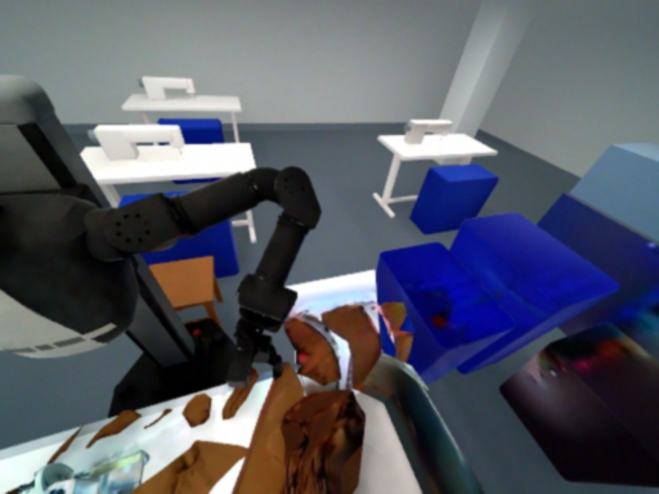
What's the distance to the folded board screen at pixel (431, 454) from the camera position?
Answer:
58.4 centimeters
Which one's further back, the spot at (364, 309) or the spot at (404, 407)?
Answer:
The spot at (364, 309)
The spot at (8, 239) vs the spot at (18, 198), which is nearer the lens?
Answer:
The spot at (8, 239)
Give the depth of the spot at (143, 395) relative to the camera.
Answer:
113.9 centimeters
